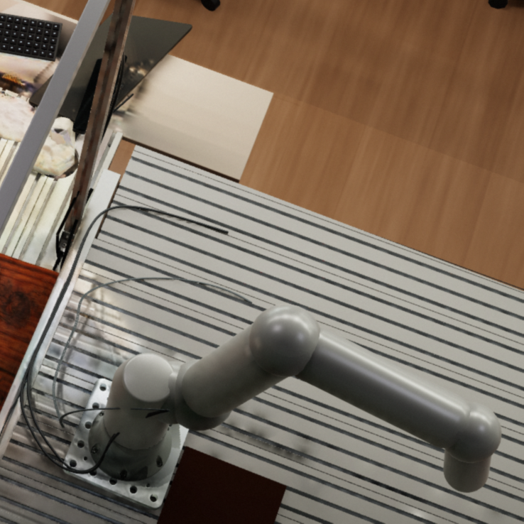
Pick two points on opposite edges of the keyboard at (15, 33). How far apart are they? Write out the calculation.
True size ≈ 10.0 cm
Endpoints: (12, 54), (19, 15)
Size in pixels = sqrt((19 - 12)^2 + (54 - 15)^2) = 40 px
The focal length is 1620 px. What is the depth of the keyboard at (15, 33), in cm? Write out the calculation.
Depth = focal length * true size / size in pixels = 1620 * 10.0 / 40 = 405.0 cm
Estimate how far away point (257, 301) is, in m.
3.533
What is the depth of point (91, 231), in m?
3.579
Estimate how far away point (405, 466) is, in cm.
338.3
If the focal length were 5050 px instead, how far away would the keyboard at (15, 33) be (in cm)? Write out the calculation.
Depth = focal length * true size / size in pixels = 5050 * 10.0 / 40 = 1262.5 cm
